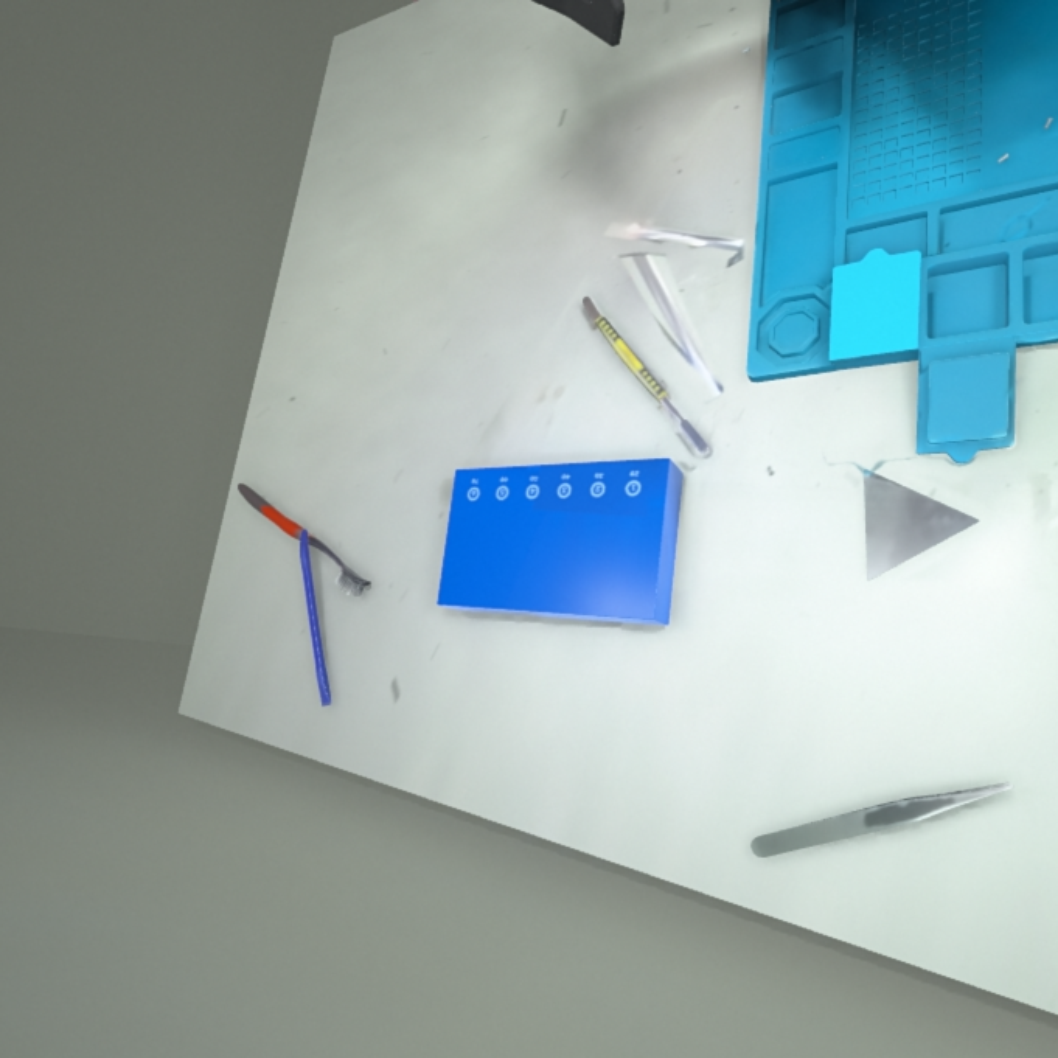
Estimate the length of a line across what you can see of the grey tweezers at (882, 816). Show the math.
True size ≈ 12.1 cm
Endpoints: (752, 849), (1011, 784)
Size in pixels = sqrt((1011 - 752)^2 + (849 - 784)^2) = 267 px
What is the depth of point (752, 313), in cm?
38.4
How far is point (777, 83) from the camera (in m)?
0.40
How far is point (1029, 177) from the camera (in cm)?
33.3
